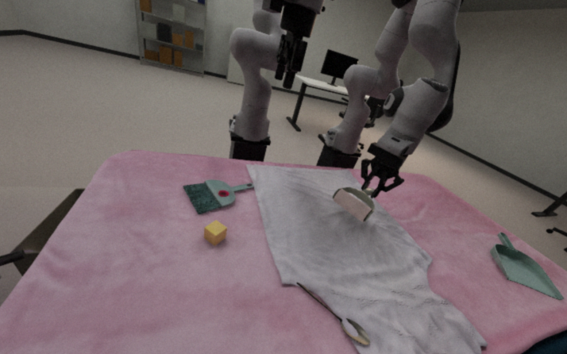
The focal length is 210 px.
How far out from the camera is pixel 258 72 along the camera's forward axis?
0.77 metres

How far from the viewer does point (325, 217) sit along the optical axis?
60.2 cm

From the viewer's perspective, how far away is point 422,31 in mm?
568

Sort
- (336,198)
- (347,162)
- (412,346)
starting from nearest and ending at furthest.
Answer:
1. (412,346)
2. (336,198)
3. (347,162)

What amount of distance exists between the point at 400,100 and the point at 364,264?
430mm

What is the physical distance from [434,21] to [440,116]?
0.25m

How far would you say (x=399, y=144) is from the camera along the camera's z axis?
517 mm

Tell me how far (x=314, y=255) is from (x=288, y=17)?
1.725 feet

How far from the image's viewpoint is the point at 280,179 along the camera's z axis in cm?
71.0

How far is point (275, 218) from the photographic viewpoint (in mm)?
546

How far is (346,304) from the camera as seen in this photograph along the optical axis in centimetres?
39.9

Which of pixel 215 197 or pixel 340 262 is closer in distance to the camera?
pixel 340 262

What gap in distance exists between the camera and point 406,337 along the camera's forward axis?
363 mm

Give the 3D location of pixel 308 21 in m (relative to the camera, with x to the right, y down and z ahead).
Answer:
(0.053, -0.334, 0.450)

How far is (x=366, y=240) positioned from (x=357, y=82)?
2.229 ft

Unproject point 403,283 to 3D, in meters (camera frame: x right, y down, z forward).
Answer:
(0.271, 0.243, 0.474)

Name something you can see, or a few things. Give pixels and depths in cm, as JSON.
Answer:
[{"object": "yellow block", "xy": [214, 230], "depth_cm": 42.8}, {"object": "utensil", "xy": [363, 336], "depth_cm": 35.7}, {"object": "lint roller", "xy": [343, 202], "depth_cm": 58.7}, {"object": "green brush", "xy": [209, 194], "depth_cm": 55.4}, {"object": "white shirt", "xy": [336, 244], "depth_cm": 52.3}, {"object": "green dustpan", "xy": [536, 275], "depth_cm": 62.8}]

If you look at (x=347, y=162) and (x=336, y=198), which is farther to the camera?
(x=347, y=162)
